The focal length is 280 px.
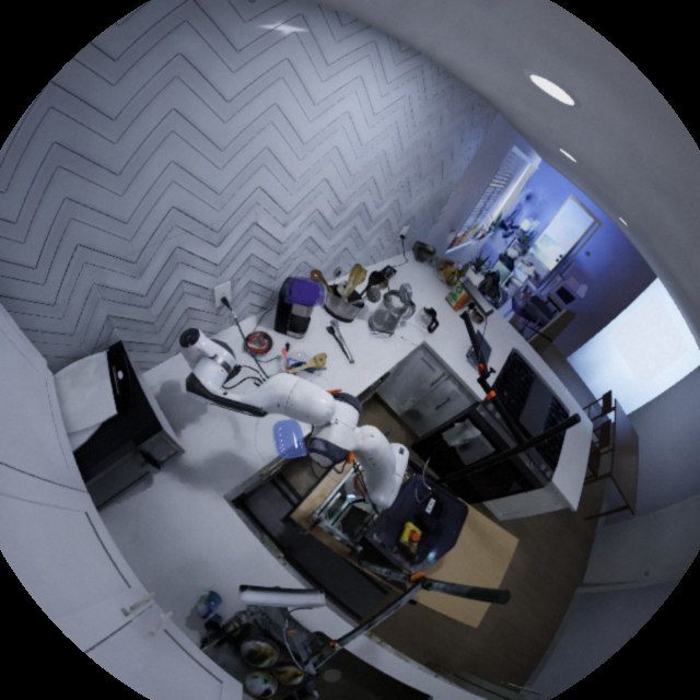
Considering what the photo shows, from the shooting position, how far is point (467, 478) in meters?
1.830

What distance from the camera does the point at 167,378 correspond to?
1024 millimetres

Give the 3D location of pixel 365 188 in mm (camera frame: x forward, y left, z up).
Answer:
(1165, -75, 765)

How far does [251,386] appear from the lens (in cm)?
113.9

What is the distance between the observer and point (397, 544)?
0.917 meters

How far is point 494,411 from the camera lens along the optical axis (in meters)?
1.482

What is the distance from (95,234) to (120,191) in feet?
0.438

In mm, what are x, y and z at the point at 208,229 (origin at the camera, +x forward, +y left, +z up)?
(768, 463, 395)

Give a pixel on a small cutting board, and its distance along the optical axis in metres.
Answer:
(100, 399), 0.581 metres

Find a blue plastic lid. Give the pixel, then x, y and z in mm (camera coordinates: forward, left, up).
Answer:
(287, 435), at (1064, 253, -346)

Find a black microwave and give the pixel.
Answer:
[136, 429]

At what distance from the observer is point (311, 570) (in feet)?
4.735

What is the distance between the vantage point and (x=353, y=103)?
0.703 meters

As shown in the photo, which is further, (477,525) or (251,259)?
(477,525)

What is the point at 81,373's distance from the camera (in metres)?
0.587

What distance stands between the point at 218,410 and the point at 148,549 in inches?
25.70

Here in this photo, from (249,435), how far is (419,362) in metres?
1.159

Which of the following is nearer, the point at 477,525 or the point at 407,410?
the point at 477,525

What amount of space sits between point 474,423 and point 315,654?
4.869 ft

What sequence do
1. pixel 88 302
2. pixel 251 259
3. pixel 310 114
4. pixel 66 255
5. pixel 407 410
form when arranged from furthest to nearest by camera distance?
pixel 407 410, pixel 251 259, pixel 310 114, pixel 88 302, pixel 66 255
